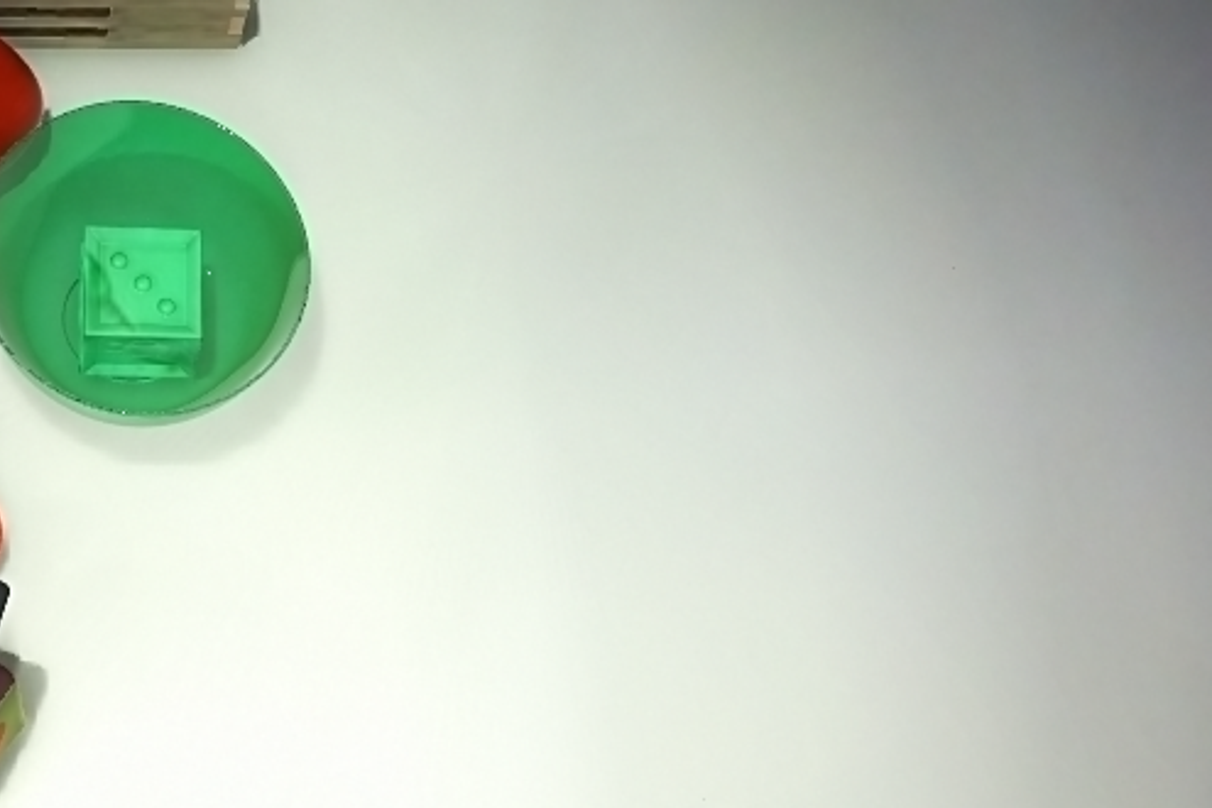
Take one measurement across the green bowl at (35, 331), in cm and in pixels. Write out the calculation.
Real span ≈ 15.2 cm
Opposite edges: (19, 142), (256, 379)
Apparent span = √((256 − 19)² + (379 − 142)²) = 335 px
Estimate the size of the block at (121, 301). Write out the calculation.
Real span ≈ 5.6 cm
Opposite edges: (78, 301), (202, 301)
Apparent span = 202 − 78 = 124 px
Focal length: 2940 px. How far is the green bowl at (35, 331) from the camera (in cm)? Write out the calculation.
Distance from the camera = focal length × real span / apparent span = 2940 × 15.2 / 335 = 133.4 cm
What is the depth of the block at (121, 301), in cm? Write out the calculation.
Distance from the camera = focal length × real span / apparent span = 2940 × 5.6 / 124 = 132.8 cm
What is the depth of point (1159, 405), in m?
1.480
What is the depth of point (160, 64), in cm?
143.5
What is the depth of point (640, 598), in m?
1.403
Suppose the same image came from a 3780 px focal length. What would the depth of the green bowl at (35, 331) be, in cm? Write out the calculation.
Distance from the camera = focal length × real span / apparent span = 3780 × 15.2 / 335 = 171.5 cm
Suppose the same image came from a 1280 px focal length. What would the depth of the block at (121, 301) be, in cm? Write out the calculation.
Distance from the camera = focal length × real span / apparent span = 1280 × 5.6 / 124 = 57.8 cm
